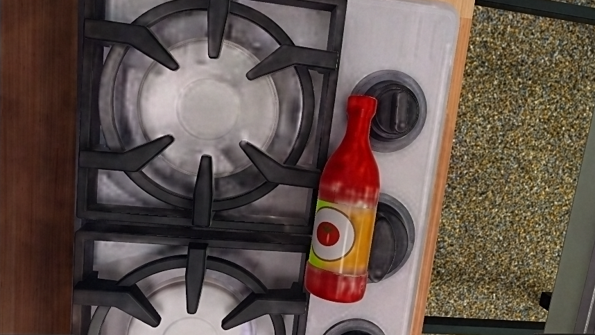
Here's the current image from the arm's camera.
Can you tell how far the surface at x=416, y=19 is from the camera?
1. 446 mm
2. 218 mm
2. 218 mm
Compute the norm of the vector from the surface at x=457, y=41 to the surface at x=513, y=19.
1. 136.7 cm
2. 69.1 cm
2. 69.1 cm
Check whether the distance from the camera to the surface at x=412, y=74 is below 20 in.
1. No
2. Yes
2. Yes
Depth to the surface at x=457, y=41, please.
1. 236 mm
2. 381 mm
1. 236 mm
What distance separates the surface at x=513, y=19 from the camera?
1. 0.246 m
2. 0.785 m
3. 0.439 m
2. 0.785 m
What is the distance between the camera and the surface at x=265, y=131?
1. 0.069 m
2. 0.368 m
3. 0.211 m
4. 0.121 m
3. 0.211 m
